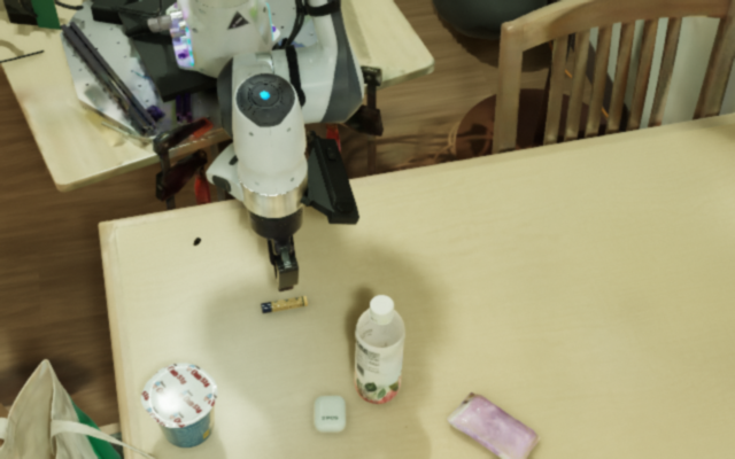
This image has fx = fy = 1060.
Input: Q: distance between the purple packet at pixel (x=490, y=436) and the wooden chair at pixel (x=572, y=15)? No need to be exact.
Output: about 0.8 metres
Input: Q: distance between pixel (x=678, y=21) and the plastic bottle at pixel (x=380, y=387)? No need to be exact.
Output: about 1.0 metres
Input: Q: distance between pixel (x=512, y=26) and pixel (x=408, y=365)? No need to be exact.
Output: about 0.7 metres
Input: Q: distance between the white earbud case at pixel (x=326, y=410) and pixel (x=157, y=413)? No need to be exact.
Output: about 0.2 metres
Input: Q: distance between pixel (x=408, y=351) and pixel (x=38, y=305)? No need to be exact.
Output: about 1.3 metres
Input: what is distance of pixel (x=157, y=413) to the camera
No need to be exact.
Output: about 1.4 metres
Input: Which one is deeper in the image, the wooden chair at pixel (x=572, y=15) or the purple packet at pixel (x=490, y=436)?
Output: the wooden chair
